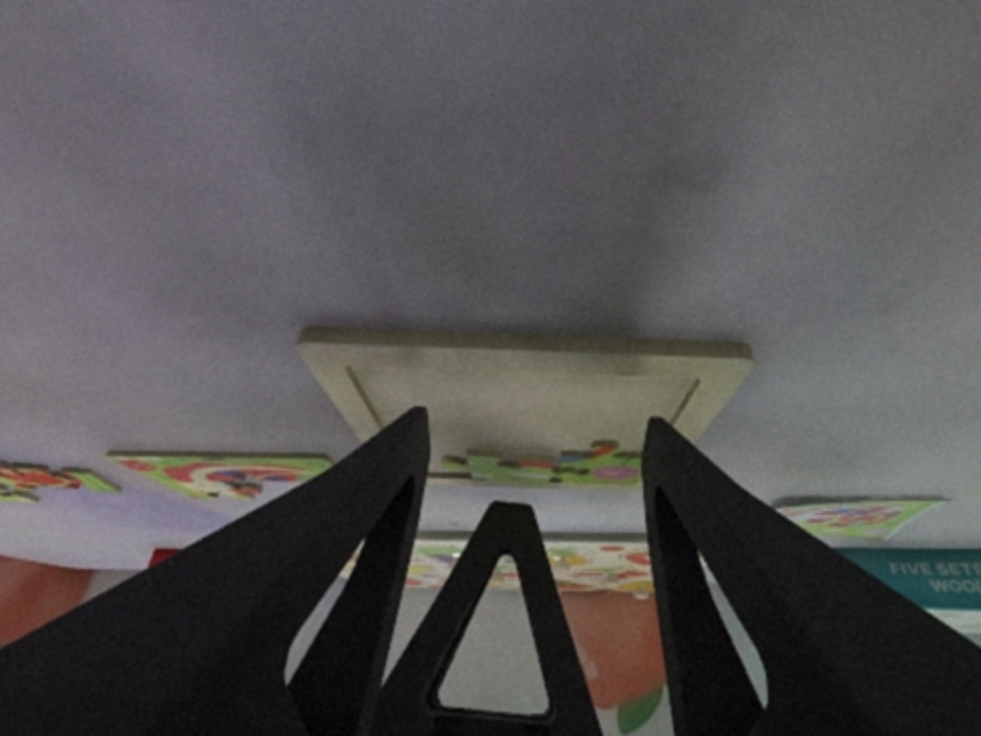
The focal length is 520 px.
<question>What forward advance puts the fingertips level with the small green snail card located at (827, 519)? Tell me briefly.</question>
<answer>The small green snail card located at (827, 519) is 8.0 cm ahead.</answer>
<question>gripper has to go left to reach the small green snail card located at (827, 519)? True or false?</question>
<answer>false</answer>
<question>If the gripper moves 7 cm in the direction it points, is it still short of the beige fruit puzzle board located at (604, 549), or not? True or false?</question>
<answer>true</answer>
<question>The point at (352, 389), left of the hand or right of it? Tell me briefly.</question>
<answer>Confirmed: left.</answer>
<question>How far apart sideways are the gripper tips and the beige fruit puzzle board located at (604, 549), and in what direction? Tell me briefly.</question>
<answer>I'd say 3.6 cm to the right.</answer>
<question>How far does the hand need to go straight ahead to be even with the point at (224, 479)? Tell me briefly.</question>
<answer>I'd say 6.1 cm.</answer>
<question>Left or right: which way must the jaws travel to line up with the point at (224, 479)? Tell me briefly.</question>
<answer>Looks like left.</answer>
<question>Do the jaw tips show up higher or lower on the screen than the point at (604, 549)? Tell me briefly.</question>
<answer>In the picture, the jaw tips appear higher than the point at (604, 549).</answer>
